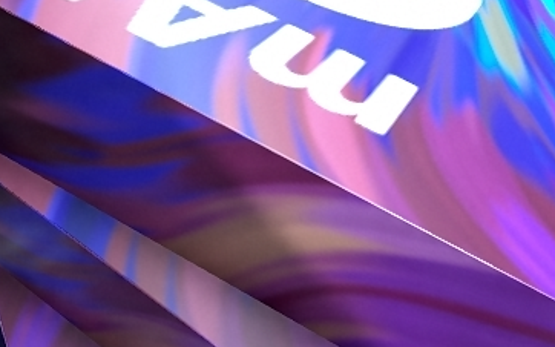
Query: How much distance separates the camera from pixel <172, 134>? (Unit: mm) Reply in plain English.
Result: Somewhere near 89 mm.
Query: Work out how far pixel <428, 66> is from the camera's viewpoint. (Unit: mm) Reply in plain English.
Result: 105 mm, roughly.
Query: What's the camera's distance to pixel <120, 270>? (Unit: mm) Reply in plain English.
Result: Maybe 104 mm.
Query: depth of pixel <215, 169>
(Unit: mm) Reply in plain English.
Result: Roughly 89 mm.
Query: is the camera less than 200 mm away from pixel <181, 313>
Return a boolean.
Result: True
